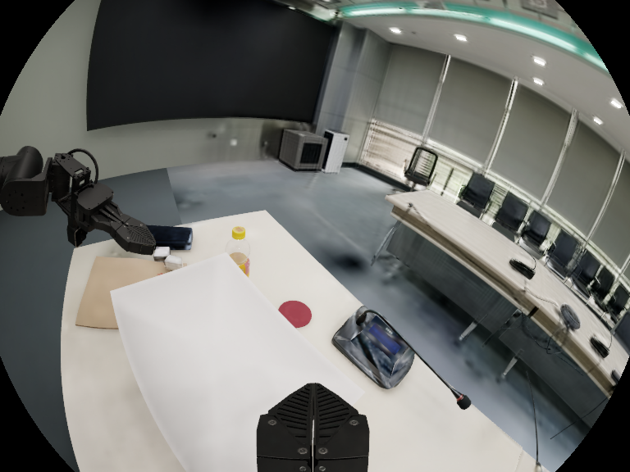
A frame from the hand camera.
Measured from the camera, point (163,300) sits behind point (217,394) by 82mm.
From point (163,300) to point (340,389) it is 273mm.
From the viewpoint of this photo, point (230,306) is 311mm away.
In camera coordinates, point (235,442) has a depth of 158mm.
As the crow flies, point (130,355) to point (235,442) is 164mm.
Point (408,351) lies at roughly 487mm from the camera.
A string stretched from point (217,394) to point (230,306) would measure 135mm.
